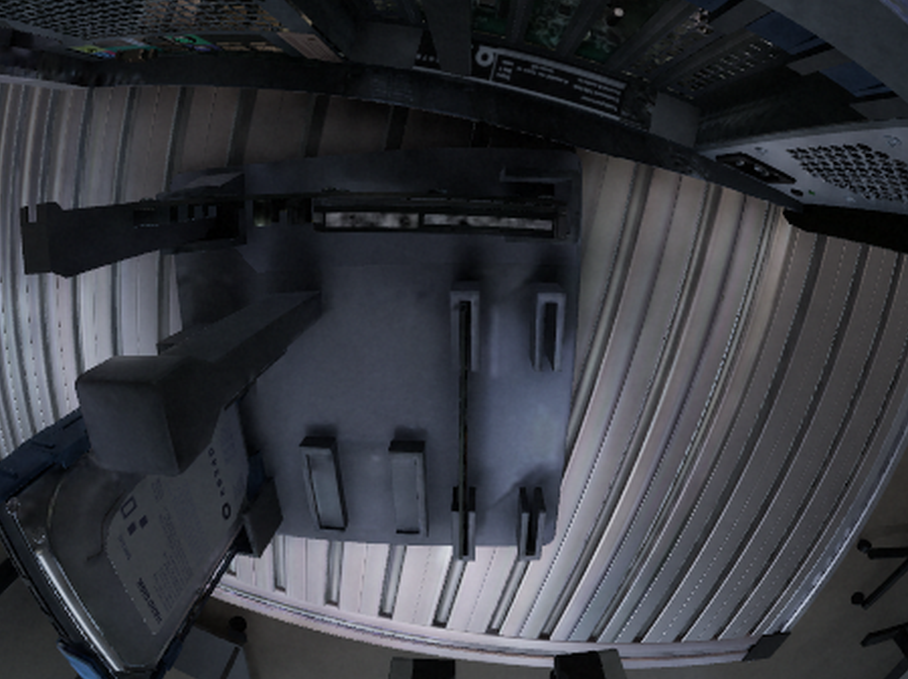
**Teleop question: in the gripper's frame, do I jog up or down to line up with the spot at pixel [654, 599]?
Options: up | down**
down

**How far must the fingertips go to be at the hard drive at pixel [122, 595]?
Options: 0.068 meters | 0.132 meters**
0.132 meters

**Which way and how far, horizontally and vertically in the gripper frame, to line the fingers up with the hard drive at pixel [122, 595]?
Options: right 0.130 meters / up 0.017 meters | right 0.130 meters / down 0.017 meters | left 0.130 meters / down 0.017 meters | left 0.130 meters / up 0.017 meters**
left 0.130 meters / down 0.017 meters

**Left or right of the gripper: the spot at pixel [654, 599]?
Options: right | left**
right

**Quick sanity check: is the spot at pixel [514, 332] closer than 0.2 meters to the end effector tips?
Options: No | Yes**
Yes

